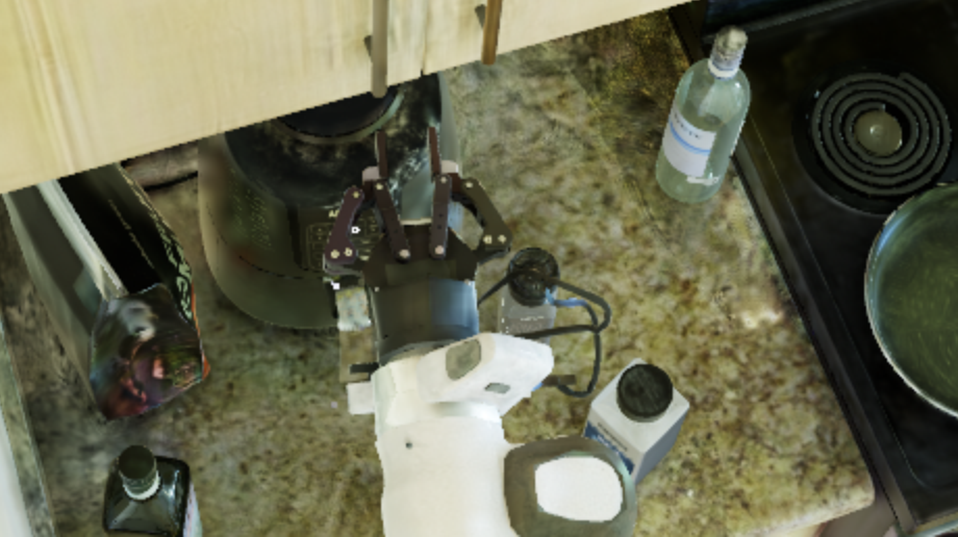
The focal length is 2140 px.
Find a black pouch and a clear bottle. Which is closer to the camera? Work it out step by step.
Black pouch: pixel (92, 261), depth: about 191.0 cm
Clear bottle: pixel (700, 109), depth: about 215.9 cm
Depths: 191.0 < 215.9
Closer: black pouch
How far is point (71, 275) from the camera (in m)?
1.96
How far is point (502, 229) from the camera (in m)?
1.53
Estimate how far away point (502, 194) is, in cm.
232.5
